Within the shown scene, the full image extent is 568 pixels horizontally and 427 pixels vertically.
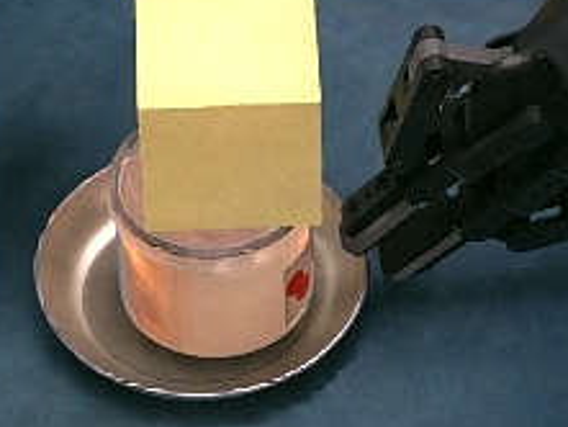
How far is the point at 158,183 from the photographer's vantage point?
139.4cm

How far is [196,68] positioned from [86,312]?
14.7cm

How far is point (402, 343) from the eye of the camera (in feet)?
4.80

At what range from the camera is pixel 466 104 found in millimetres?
1415

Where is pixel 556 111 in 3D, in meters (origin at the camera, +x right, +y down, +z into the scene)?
(0.105, -0.039, 1.401)

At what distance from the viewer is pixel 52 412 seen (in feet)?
4.74

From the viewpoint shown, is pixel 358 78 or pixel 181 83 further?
pixel 358 78

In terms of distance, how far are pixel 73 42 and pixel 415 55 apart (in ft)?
0.79

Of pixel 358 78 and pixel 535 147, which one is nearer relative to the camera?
pixel 535 147

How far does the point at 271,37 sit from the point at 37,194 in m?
0.18

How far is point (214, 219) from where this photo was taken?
1.41m

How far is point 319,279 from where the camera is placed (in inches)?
58.53

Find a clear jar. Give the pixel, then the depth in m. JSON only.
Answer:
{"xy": [165, 304], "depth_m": 1.436}

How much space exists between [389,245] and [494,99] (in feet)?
0.34

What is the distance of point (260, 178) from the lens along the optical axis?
1.39m

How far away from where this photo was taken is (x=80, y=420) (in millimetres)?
1441

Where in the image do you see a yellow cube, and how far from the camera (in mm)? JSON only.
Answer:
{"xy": [232, 124], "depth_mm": 1371}

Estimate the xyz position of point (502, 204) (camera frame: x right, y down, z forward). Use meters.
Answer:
(0.086, -0.004, 1.430)

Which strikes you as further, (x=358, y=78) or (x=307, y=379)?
(x=358, y=78)
